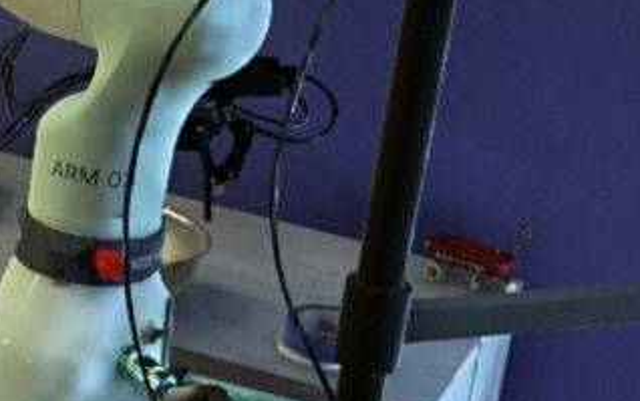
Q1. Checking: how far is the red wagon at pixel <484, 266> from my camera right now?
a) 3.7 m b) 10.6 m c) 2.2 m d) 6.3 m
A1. c)

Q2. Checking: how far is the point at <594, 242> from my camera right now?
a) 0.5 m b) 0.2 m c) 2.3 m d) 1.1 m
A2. c)

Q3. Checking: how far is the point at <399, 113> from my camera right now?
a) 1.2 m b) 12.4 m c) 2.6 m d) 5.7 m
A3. a)

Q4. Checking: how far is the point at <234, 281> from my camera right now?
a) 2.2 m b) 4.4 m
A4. a)

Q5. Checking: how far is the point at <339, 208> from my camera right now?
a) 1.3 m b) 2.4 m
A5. b)

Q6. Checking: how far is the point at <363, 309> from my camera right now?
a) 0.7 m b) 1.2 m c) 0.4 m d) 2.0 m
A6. b)

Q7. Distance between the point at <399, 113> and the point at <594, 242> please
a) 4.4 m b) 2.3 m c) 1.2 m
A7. c)

